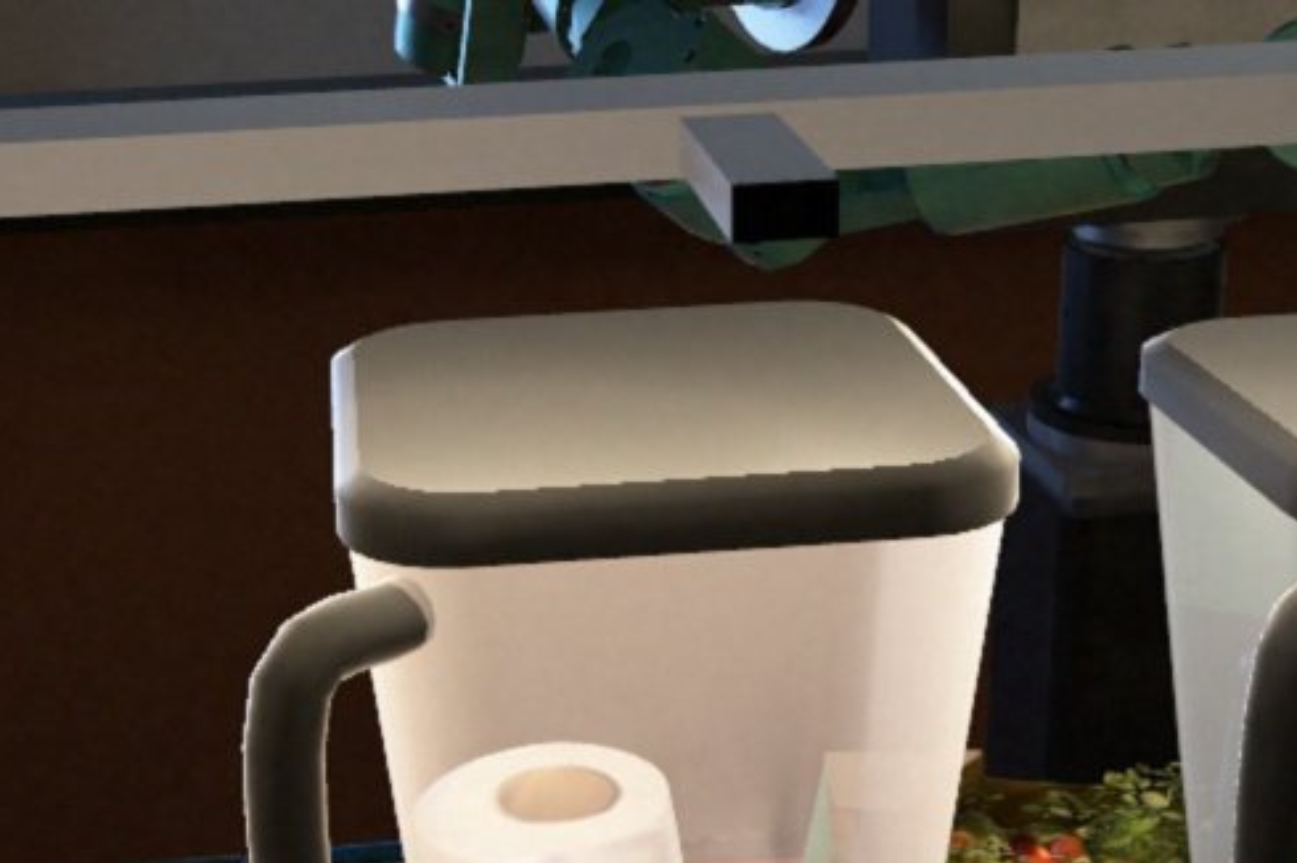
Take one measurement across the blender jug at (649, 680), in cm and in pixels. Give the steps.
True size ≈ 17.1 cm
Edges: (251, 680), (976, 680)
Size in pixels = 976 - 251 = 725 px
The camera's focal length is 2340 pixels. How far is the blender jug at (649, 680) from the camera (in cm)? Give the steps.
Depth = focal length · true size / size in pixels = 2340 · 17.1 / 725 = 55.2 cm
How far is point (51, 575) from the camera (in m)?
2.37
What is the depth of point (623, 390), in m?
0.59
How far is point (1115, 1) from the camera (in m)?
1.33
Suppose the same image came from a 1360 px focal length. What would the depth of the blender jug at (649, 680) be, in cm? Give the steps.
Depth = focal length · true size / size in pixels = 1360 · 17.1 / 725 = 32.1 cm
